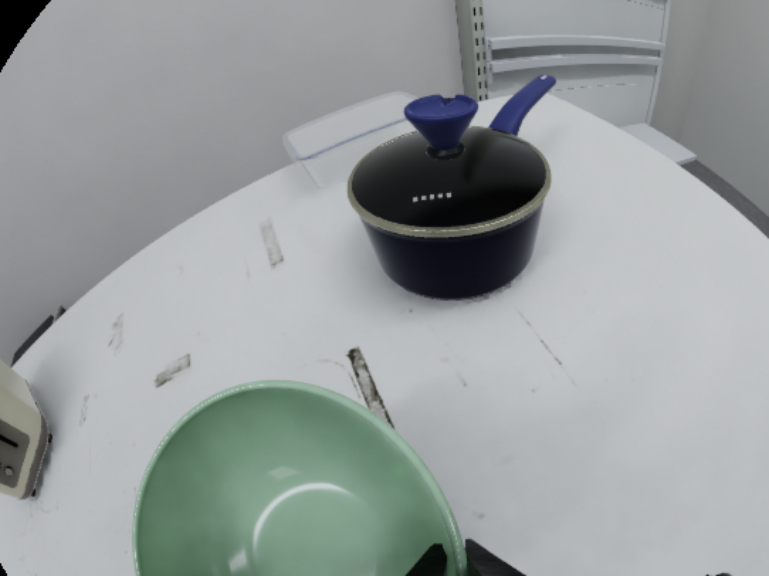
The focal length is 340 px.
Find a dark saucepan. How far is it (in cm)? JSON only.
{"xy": [467, 271], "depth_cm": 24.8}
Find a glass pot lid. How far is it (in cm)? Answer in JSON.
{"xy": [511, 180], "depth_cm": 22.5}
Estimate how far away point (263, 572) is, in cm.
11.5
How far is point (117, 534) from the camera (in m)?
0.183
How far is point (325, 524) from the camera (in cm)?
12.8
